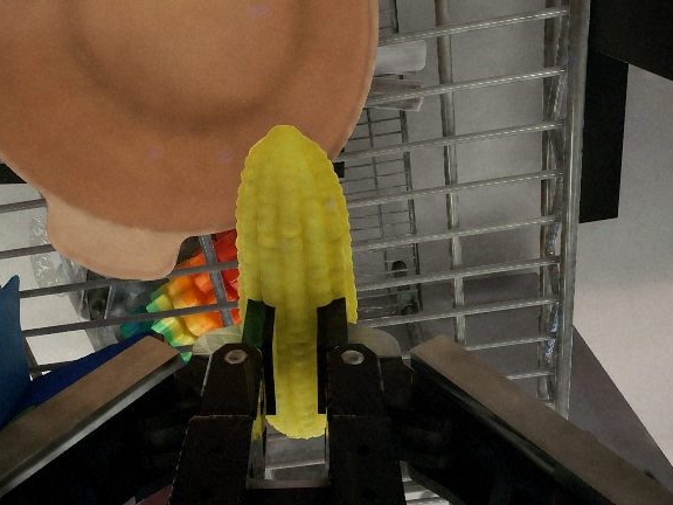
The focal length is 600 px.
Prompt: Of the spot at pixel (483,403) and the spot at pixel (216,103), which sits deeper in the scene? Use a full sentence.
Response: Between the spot at pixel (483,403) and the spot at pixel (216,103), the greater distance from the camera belongs to the spot at pixel (216,103).

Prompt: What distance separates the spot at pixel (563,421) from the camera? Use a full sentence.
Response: Judging by eye, the spot at pixel (563,421) is 10.9 cm from the camera.

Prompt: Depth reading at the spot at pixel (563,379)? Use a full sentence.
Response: Looking through the camera, the spot at pixel (563,379) is about 28.3 cm away.

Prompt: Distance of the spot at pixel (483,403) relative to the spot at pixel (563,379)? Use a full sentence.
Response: Measured point to point, the spot at pixel (563,379) and the spot at pixel (483,403) are 19.0 cm apart.

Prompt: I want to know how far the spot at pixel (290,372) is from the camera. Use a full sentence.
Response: In this image, the depth of the spot at pixel (290,372) is roughly 15.9 cm.

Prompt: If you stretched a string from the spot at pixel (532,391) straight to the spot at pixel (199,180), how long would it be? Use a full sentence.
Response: The direct distance between the spot at pixel (532,391) and the spot at pixel (199,180) works out to 74.0 cm.

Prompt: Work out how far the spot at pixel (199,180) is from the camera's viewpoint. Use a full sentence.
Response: In camera coordinates, the spot at pixel (199,180) has a depth of 20.8 cm.

